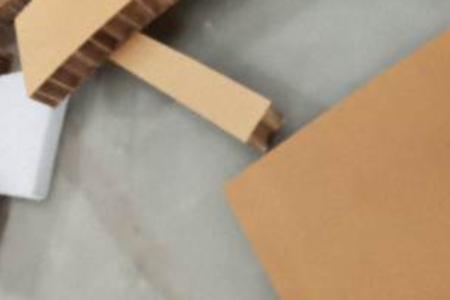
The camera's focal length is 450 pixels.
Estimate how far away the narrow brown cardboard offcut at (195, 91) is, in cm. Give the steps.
Physical size ≈ 2.6 cm
Edges: (187, 106), (210, 68)
Size in the image = √((210 − 187)² + (106 − 68)²) = 44 px
Distance from the camera = focal length × physical size / size in the image = 450 × 2.6 / 44 = 26.6 cm
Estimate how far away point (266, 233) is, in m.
0.224
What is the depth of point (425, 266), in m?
0.194
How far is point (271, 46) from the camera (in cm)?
26.7
